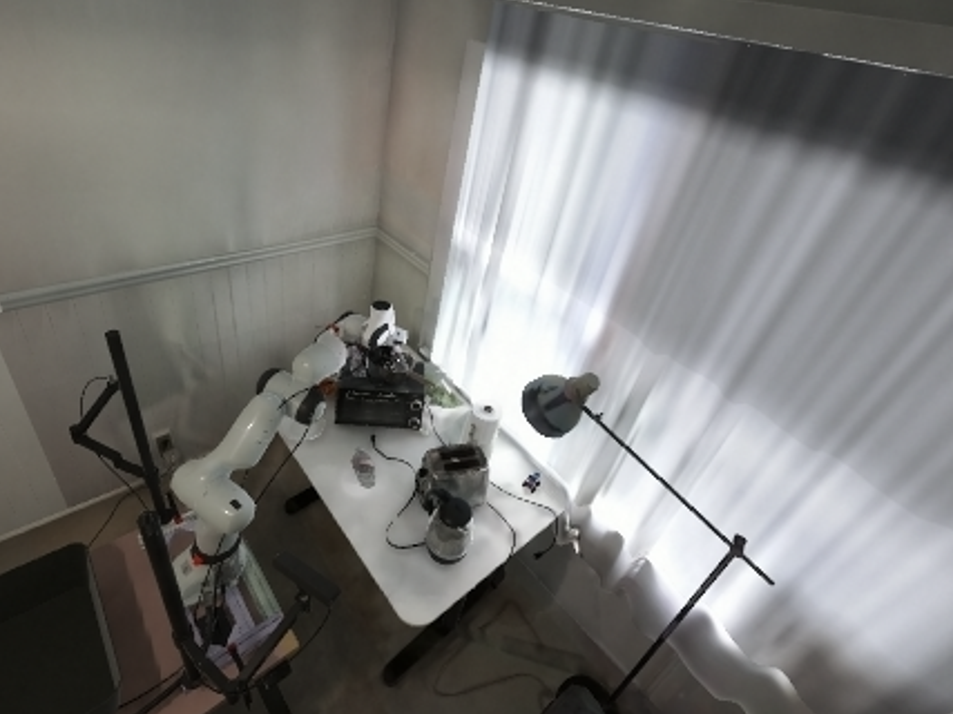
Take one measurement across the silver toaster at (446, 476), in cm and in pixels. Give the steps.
Physical size: about 27.8 cm
Edge pixels: (415, 478), (488, 475)
Size in pixels = sqrt((488 - 415)^2 + (478 - 475)^2) = 73 px
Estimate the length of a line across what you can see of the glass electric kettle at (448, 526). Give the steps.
Physical size: about 22.7 cm
Edge pixels: (448, 493), (448, 564)
Size in pixels = 564 - 493 = 71 px
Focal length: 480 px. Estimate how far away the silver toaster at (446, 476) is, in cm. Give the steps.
Distance from the camera = focal length * physical size / size in pixels = 480 * 27.8 / 73 = 182.8 cm
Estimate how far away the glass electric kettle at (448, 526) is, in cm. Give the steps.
Distance from the camera = focal length * physical size / size in pixels = 480 * 22.7 / 71 = 153.5 cm
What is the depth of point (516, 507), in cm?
184.2
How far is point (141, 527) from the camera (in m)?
0.88
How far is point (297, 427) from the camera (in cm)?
198.3
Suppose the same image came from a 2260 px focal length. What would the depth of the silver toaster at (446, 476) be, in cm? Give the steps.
Distance from the camera = focal length * physical size / size in pixels = 2260 * 27.8 / 73 = 860.7 cm
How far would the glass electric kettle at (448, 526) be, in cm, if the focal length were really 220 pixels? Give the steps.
Distance from the camera = focal length * physical size / size in pixels = 220 * 22.7 / 71 = 70.3 cm
